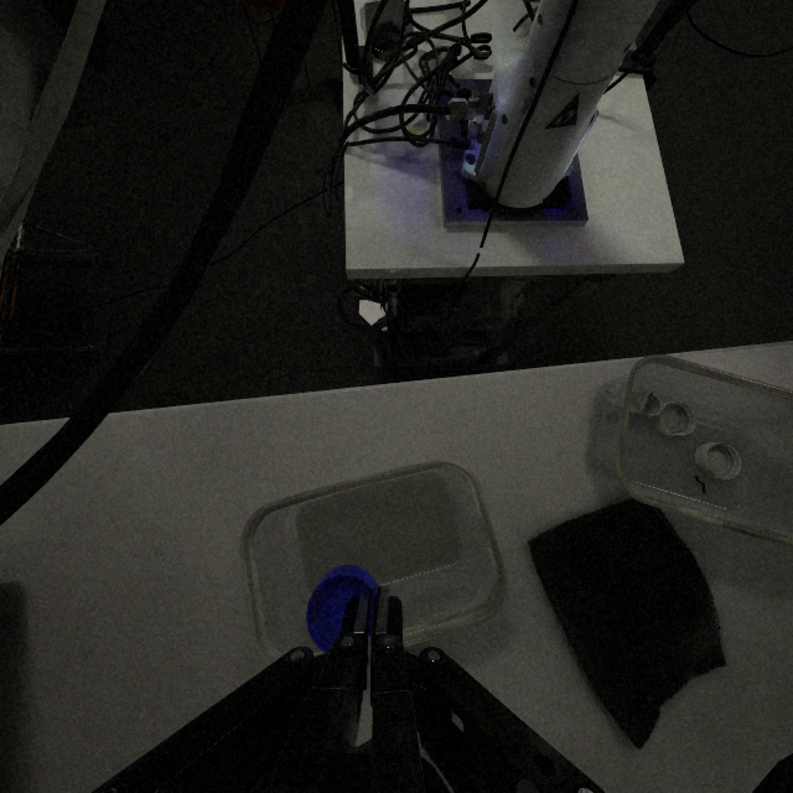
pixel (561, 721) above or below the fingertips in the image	below
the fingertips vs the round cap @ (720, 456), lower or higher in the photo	lower
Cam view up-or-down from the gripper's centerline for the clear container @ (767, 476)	up
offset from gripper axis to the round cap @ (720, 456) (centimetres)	right: 31.6, up: 7.4
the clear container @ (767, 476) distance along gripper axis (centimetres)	6.8
